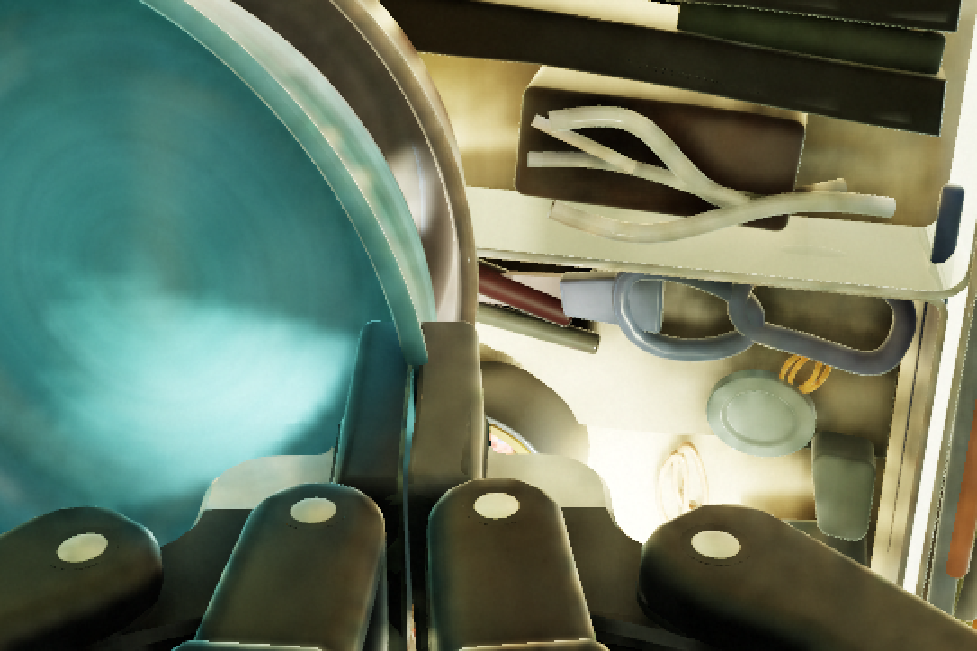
The gripper tips — how far from the blue scissors located at column 636, row 310, in metres? Roughly is fine. 0.27 metres.
From the camera, how far is the grey-green rod located at column 520, row 321, in metres? Roughly is fine. 0.43 metres.
Gripper pointing at the grey-green rod located at column 520, row 321 with under 0.05 metres of offset from its axis? No.
